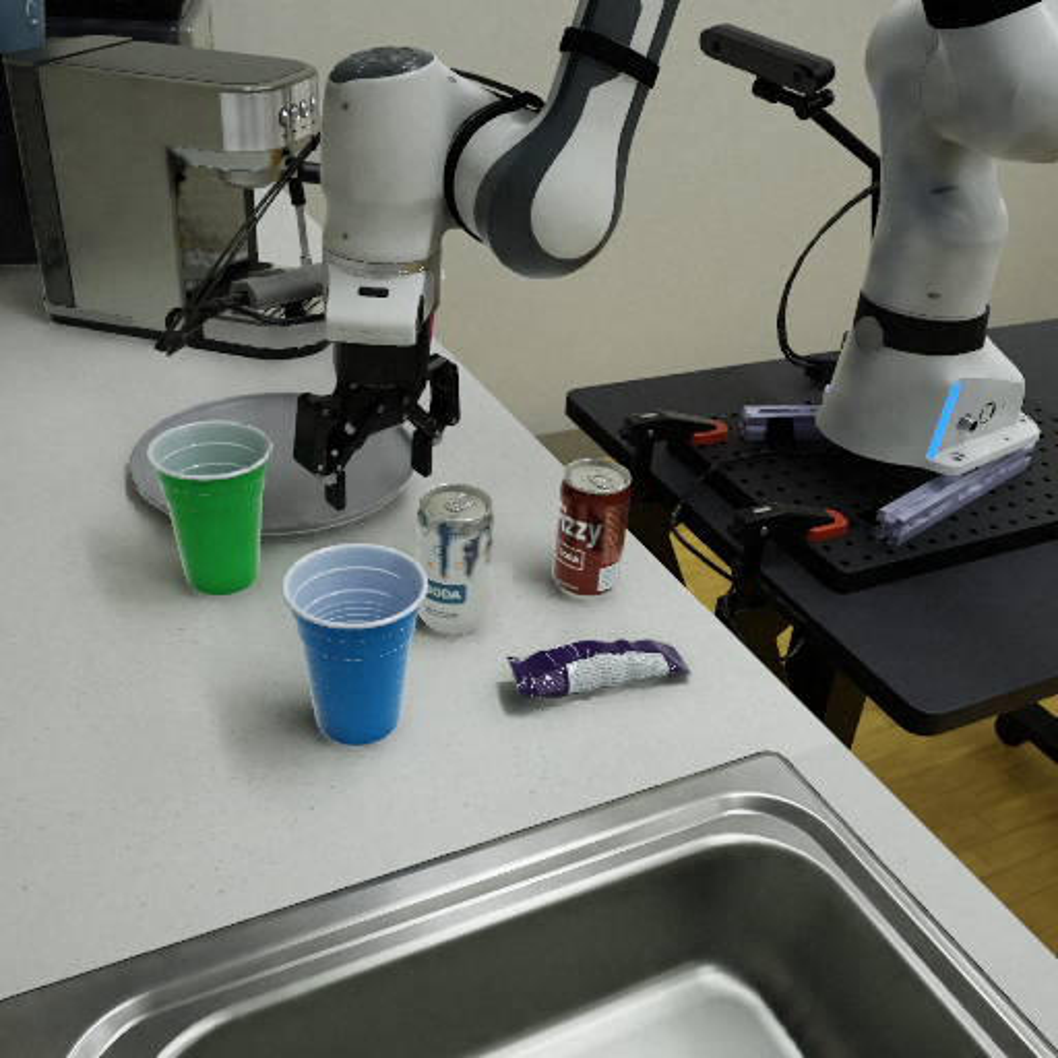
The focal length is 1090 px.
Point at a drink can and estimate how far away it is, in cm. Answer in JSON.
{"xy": [583, 509], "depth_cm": 84.0}
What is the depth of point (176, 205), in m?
1.181
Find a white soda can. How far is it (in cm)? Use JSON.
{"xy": [455, 598], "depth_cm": 81.5}
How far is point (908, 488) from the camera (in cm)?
108.0
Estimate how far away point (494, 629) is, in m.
0.849
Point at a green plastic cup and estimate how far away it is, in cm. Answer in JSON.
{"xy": [207, 538], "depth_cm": 82.4}
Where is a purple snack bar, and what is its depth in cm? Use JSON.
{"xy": [637, 666], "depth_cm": 79.1}
